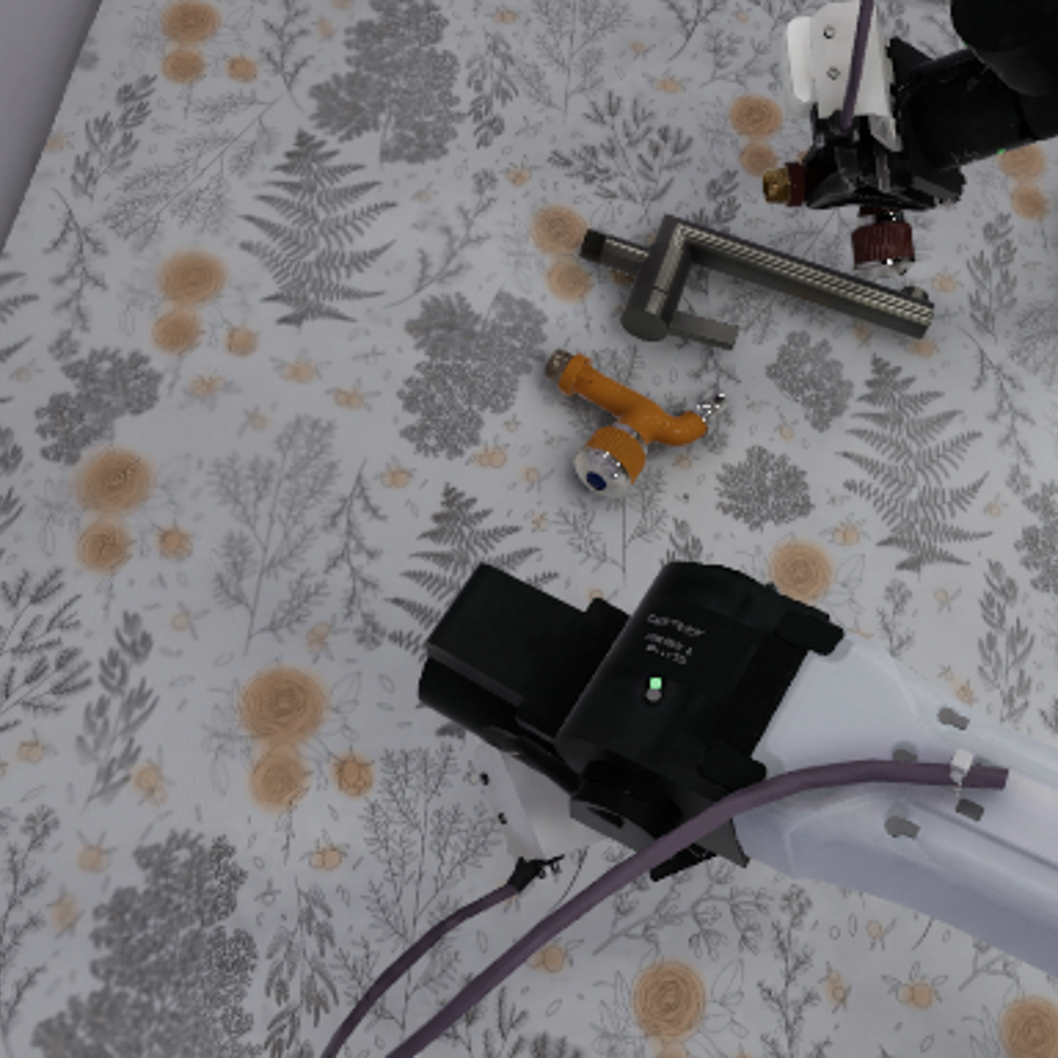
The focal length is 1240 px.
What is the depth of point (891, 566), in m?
0.782
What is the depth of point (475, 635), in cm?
42.5
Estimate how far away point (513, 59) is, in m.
0.904
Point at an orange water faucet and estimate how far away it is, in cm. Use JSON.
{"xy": [577, 376], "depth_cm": 77.7}
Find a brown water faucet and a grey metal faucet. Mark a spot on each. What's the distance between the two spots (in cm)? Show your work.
Brown water faucet: pixel (894, 252), depth ≈ 75.5 cm
Grey metal faucet: pixel (643, 312), depth ≈ 79.4 cm
Offset across the image ≈ 15.7 cm
Depth offset = 79.4 − 75.5 = 3.9 cm
Distance = √(offset across the image² + depth offset²) = √(15.7² + 3.9²) = 16.2 cm
